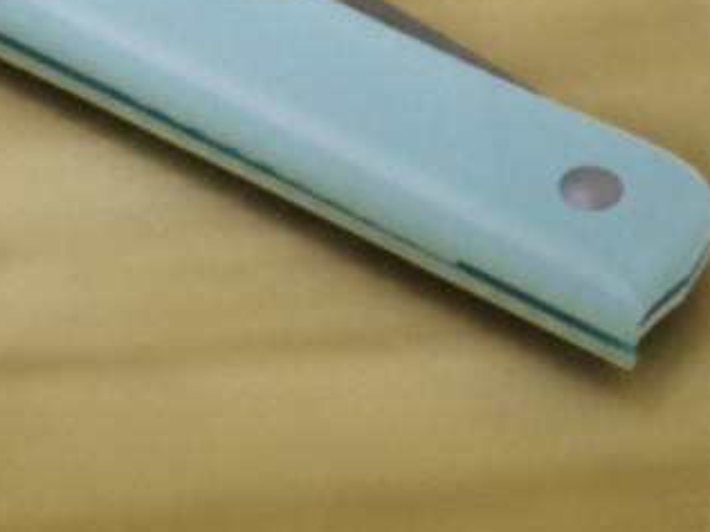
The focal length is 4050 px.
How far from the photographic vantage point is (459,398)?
329 mm

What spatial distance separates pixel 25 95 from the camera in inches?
13.86

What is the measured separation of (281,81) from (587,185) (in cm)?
2.8

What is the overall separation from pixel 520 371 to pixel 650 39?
0.144ft

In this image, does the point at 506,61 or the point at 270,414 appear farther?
the point at 506,61

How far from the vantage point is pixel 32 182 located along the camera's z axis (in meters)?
0.344

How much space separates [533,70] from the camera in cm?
35.8

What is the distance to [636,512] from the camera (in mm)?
322

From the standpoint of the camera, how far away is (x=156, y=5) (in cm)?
34.7

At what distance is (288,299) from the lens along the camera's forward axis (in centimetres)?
33.6

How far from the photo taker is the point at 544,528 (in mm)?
320

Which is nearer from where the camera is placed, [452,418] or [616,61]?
[452,418]

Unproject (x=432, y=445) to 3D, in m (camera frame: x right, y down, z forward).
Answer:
(0.006, 0.014, 0.326)

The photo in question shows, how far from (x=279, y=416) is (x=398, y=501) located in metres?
0.013

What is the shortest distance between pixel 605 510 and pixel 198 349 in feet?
0.119

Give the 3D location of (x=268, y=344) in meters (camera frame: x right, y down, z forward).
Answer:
(-0.007, 0.006, 0.332)
